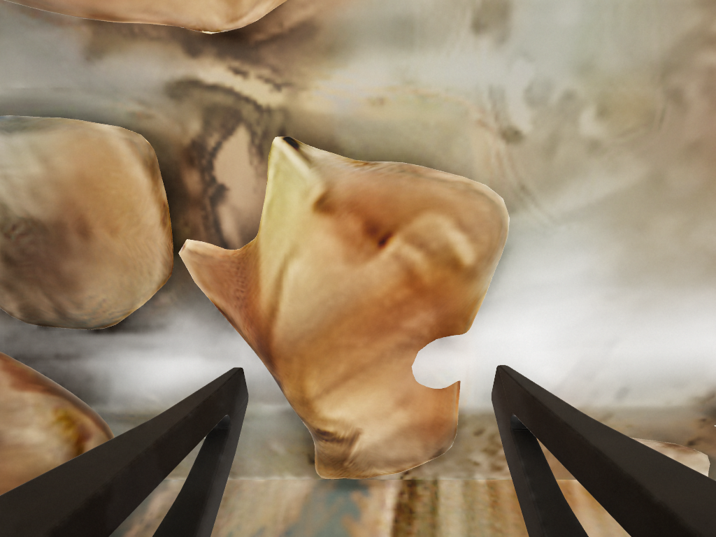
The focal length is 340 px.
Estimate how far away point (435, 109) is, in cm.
9.6
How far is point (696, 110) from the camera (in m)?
0.094
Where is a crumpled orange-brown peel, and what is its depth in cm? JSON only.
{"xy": [337, 295], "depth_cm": 8.3}
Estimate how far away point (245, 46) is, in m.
0.092
